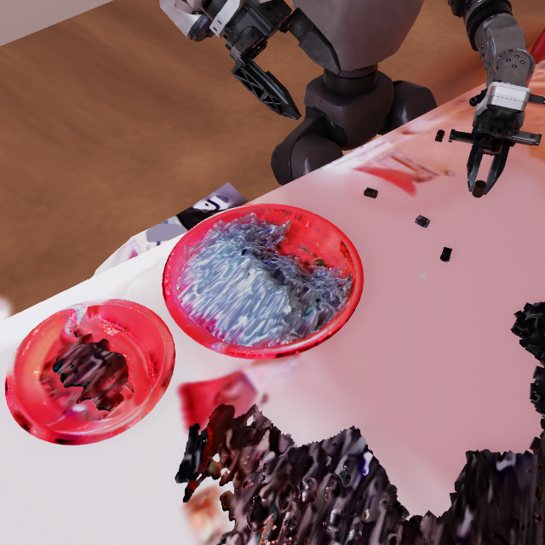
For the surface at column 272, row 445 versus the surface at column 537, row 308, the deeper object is the surface at column 537, row 308.
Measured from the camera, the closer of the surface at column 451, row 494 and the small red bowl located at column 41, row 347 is the surface at column 451, row 494.
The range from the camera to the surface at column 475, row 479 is 0.47 m.
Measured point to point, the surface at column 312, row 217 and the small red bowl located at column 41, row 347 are 0.35 m apart.
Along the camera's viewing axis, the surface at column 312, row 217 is 0.70 m out.
